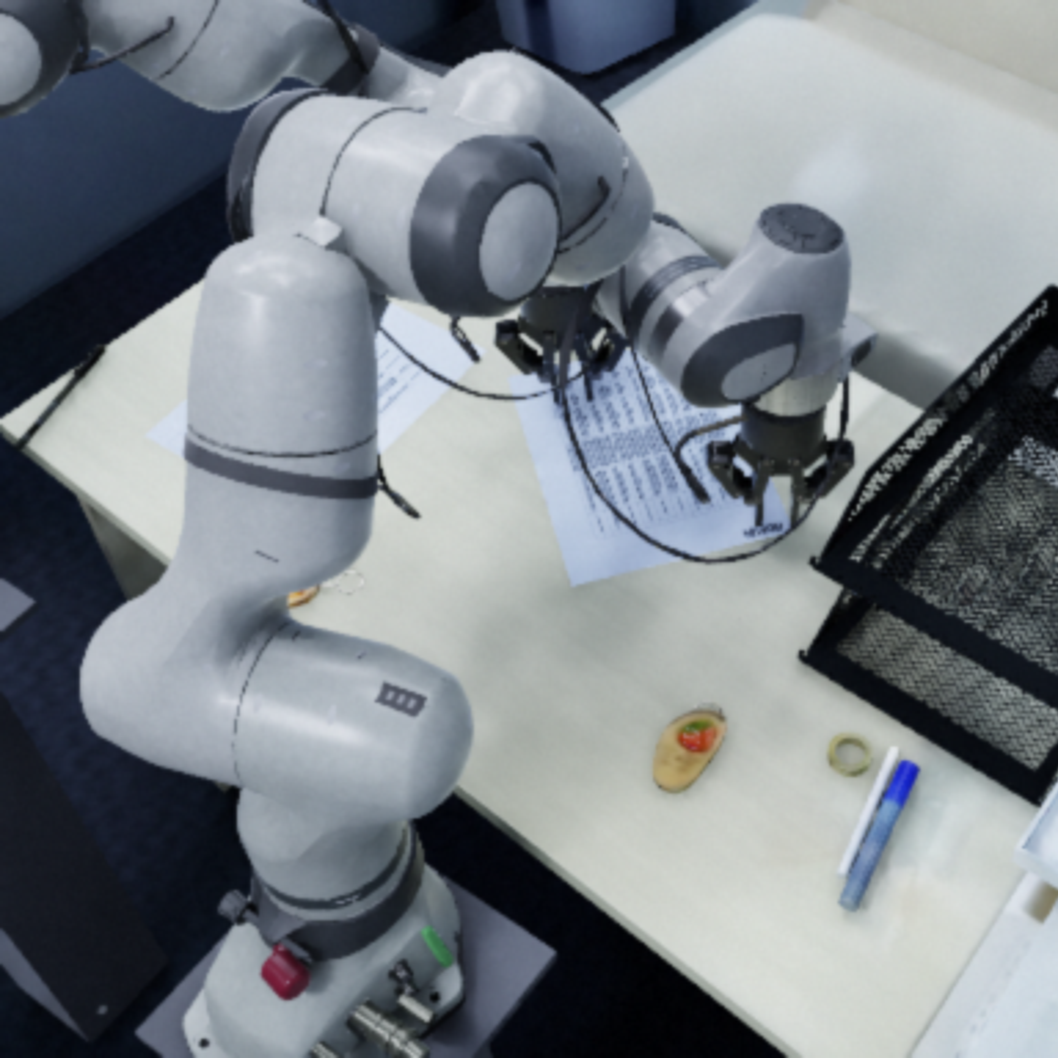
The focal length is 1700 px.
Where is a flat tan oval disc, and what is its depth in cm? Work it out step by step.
Position in the image: (703, 734)
Edges: (664, 729), (710, 760)
Size in the image = √((710 - 664)² + (760 - 729)²) = 55 px
Physical size ≈ 5.0 cm
Distance from the camera = focal length × physical size / size in the image = 1700 × 5.0 / 55 = 154.5 cm
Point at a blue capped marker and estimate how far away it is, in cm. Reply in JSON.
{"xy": [874, 852], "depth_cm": 137.9}
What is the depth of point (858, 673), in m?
1.493
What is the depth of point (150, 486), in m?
1.662
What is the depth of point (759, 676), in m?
1.509
